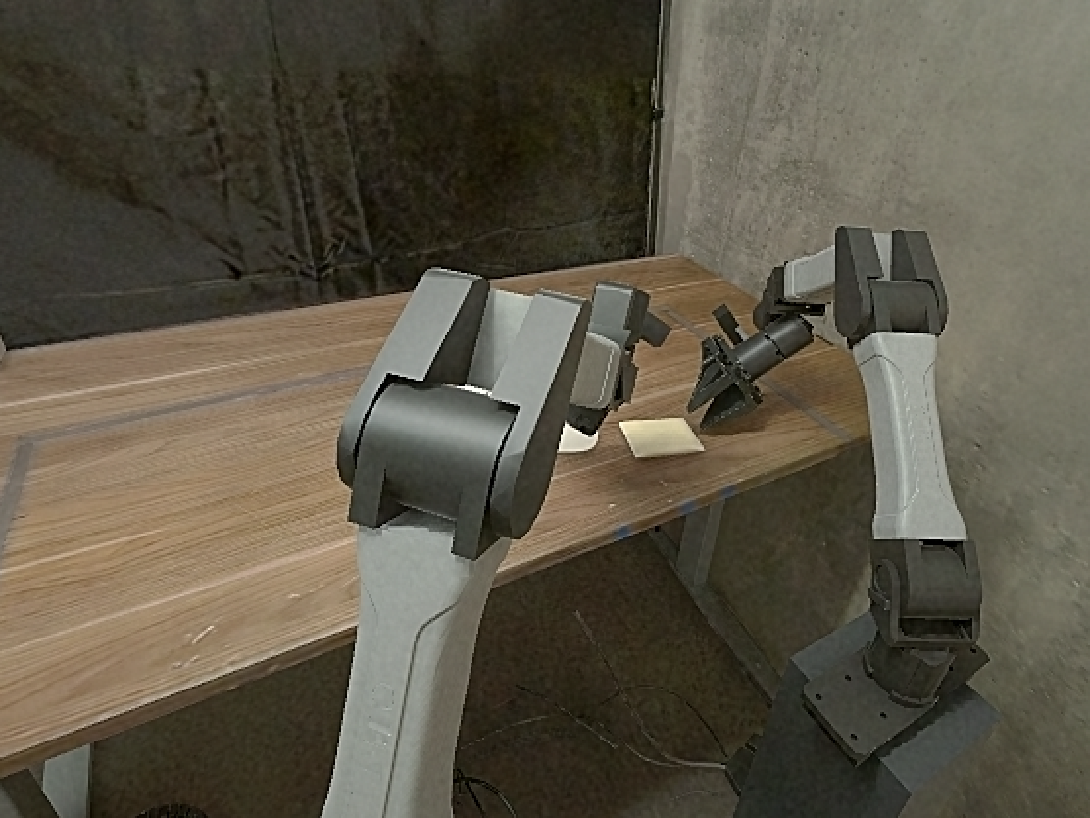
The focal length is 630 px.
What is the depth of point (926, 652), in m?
0.560
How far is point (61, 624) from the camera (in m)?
0.606
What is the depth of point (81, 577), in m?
0.653
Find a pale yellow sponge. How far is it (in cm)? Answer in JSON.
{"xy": [645, 432], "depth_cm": 91.5}
